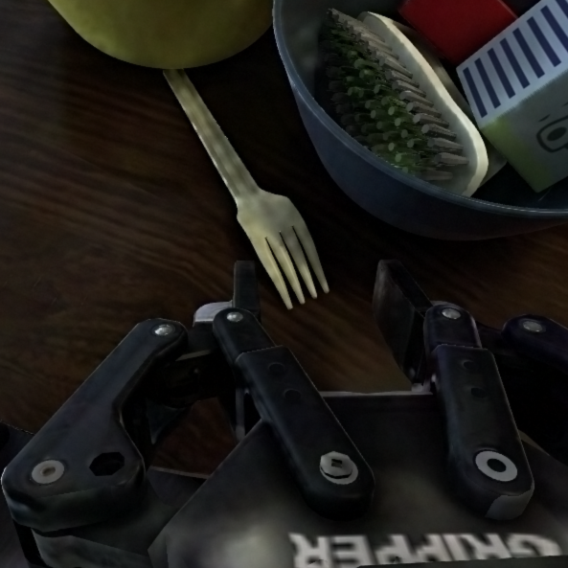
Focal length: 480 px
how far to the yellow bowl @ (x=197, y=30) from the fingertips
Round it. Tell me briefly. I estimate 5 in.
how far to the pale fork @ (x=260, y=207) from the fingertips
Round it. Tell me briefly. I estimate 2 in.
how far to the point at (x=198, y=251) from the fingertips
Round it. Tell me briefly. I estimate 3 in.
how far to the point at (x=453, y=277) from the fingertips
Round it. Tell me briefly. I estimate 3 in.
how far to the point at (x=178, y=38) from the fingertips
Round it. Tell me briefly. I estimate 5 in.
